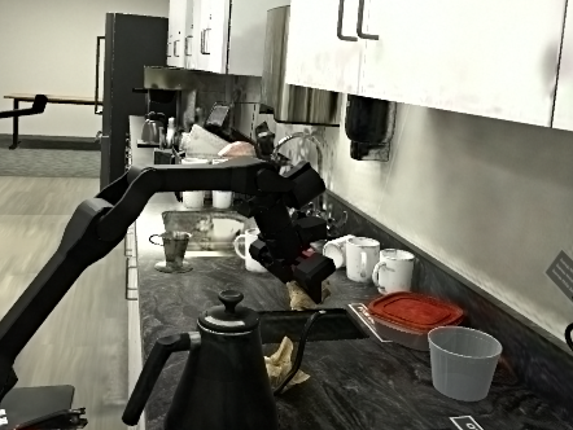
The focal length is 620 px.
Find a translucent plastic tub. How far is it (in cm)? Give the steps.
Location: (451, 376)
Opposite edges: (430, 352), (493, 373)
Span in pixels = sqrt((493 - 430)^2 + (373 - 352)^2) = 66 px
Actual span ≈ 10.0 cm
Distance from the camera = focal length * actual span / span in pixels = 620 * 10.0 / 66 = 93.9 cm
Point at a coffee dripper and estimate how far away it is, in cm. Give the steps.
Location: (171, 238)
Opposite edges: (169, 231), (172, 273)
Span in pixels = sqrt((172 - 169)^2 + (273 - 231)^2) = 42 px
Actual span ≈ 10.2 cm
Distance from the camera = focal length * actual span / span in pixels = 620 * 10.2 / 42 = 150.6 cm
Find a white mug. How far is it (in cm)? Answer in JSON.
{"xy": [396, 264], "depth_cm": 136.2}
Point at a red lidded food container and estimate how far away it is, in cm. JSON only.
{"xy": [397, 332], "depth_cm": 112.5}
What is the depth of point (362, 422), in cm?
87.5
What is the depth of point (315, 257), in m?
1.016
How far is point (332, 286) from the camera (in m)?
1.424
